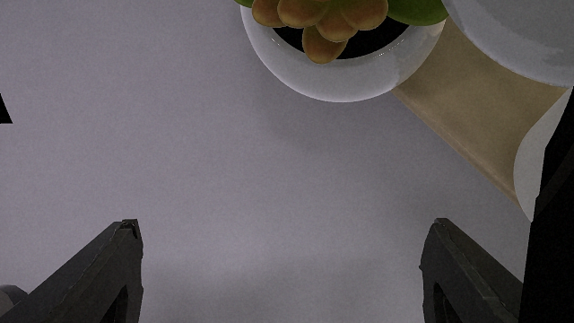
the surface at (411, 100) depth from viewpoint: 0.17 m
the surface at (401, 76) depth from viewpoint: 0.15 m
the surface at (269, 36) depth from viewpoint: 0.14 m
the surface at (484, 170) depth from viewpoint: 0.17 m
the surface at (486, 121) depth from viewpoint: 0.17 m
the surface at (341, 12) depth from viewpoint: 0.12 m
